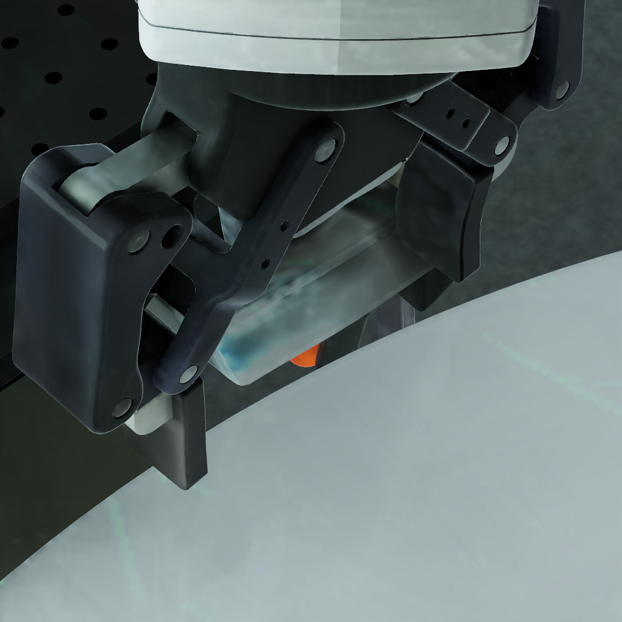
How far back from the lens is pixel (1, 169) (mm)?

832

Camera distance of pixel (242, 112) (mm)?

477

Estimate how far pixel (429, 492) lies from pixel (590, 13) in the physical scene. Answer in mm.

1323

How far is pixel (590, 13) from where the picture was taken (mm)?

2091

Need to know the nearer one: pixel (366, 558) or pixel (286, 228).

pixel (286, 228)

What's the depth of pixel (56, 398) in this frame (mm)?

506

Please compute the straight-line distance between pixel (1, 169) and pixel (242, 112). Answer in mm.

366

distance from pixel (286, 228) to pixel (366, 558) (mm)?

314

